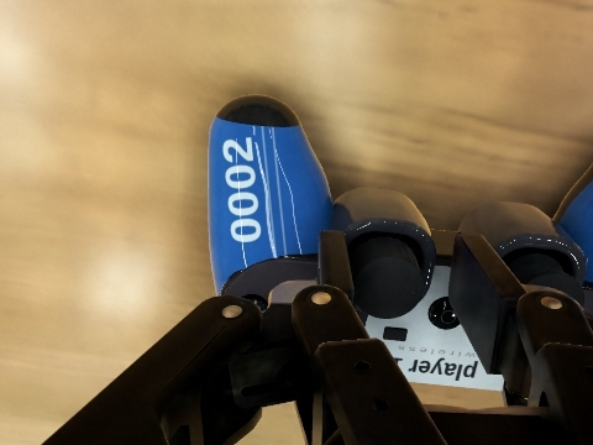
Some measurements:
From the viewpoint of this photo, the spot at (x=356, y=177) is 203 millimetres away.
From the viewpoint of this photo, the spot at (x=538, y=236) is 166 millimetres away.
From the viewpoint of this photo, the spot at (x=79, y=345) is 230 millimetres away.
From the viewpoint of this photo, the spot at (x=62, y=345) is 230 millimetres away.
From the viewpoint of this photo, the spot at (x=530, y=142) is 198 millimetres away.
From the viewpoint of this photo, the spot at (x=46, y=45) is 185 millimetres away.
